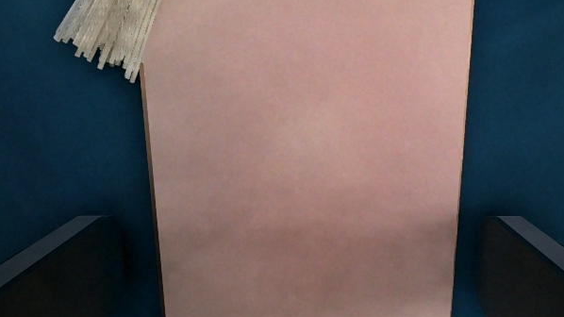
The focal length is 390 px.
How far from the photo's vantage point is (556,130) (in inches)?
3.19

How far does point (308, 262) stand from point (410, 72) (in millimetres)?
47

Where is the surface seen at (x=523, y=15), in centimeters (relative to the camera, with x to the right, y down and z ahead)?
(5.0, -3.0, 7.6)

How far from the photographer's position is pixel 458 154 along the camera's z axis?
0.269 ft

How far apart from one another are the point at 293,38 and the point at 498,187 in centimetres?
5.6

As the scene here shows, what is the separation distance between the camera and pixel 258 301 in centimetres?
9.2

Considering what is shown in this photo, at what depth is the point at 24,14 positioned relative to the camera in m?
0.09

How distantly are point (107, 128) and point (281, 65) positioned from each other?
42 millimetres

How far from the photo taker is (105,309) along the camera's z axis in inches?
3.41

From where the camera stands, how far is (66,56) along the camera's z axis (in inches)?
3.39

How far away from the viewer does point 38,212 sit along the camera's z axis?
95 millimetres

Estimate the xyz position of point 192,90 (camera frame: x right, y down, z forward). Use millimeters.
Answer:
(-18, -14, 80)

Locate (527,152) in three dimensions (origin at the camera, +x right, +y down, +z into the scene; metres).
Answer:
(0.055, -0.001, 0.083)

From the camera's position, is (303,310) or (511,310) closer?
(511,310)

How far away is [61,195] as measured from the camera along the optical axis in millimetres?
94

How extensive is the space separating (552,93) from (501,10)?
2.1cm

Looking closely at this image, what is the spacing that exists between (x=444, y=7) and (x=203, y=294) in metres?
0.08

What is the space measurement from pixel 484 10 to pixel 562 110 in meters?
0.03

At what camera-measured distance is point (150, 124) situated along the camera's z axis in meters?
0.08
